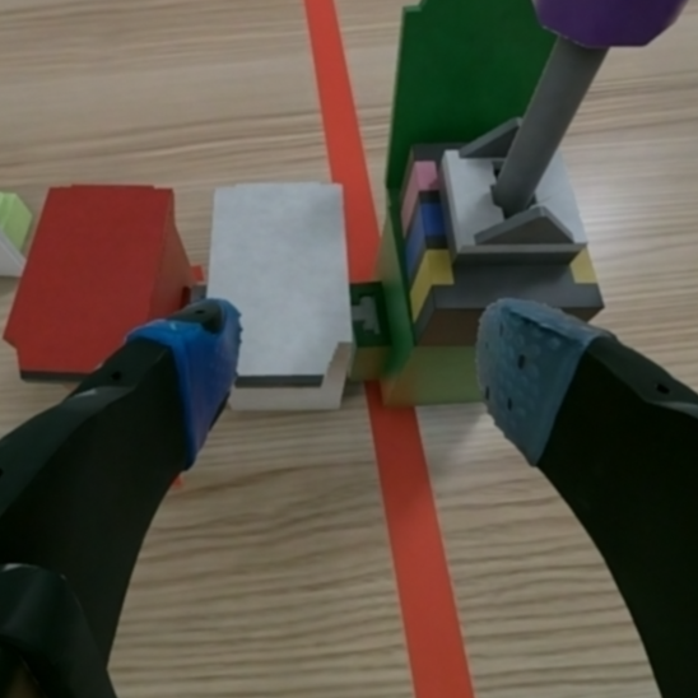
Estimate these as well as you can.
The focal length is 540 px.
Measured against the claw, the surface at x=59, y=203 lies left.
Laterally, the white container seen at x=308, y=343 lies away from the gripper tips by 0.8 centimetres left.
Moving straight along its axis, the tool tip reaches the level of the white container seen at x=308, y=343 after 2.7 centimetres.
